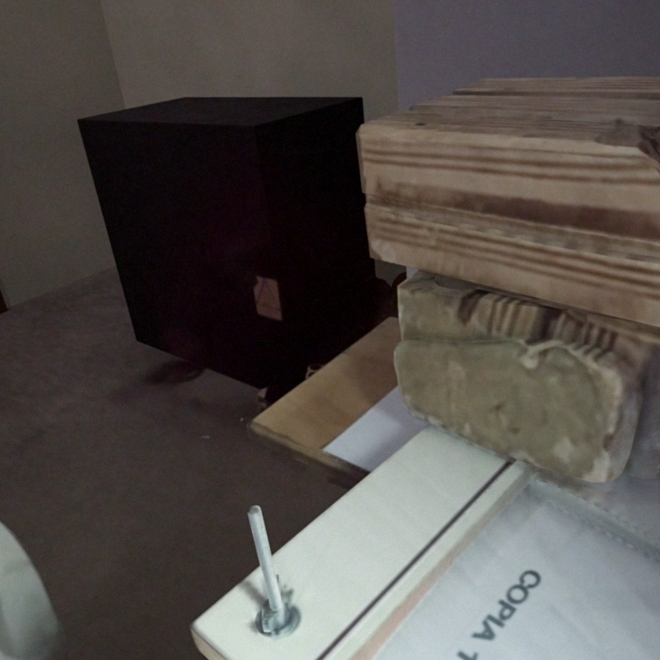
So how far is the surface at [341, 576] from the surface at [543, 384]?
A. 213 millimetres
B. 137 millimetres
B. 137 millimetres
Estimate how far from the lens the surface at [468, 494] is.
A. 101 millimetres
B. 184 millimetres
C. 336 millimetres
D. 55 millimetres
C. 336 millimetres
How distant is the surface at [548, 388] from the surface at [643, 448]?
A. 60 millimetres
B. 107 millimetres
A. 60 millimetres
